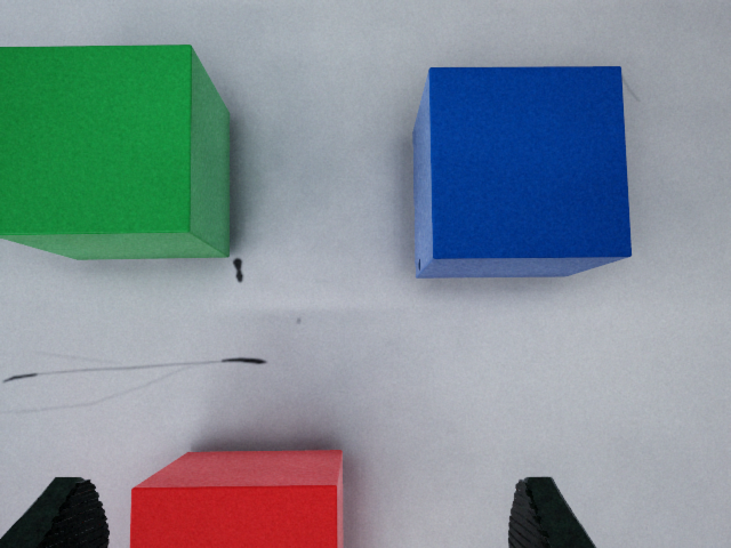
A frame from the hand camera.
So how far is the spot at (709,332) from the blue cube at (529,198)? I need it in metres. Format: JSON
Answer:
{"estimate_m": 0.094}
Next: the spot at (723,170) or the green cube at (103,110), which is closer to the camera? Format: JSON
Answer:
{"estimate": "green cube at (103,110)"}
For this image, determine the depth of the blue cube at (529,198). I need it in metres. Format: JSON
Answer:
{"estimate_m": 0.155}
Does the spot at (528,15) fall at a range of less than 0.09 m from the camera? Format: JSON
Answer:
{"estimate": false}
